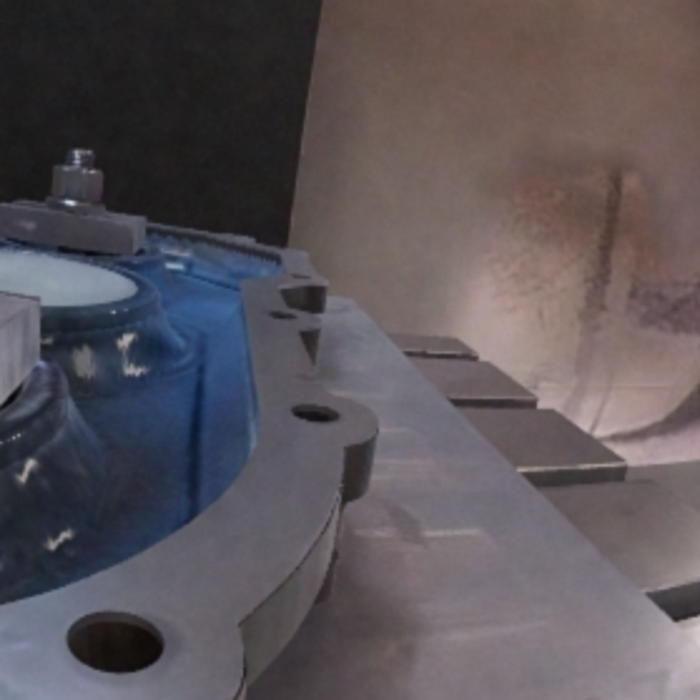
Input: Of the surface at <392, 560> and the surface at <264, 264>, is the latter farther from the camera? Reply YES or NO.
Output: YES
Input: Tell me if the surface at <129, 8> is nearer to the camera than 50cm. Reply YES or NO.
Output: NO
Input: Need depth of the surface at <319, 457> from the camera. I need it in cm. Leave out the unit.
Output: 10.8
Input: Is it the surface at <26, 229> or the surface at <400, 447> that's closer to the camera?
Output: surface at <400, 447>
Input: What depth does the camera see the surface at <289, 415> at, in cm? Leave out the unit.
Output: 12.5
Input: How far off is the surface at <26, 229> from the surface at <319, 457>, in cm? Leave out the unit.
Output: 23.7
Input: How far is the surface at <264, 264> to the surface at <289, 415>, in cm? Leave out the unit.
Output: 24.9
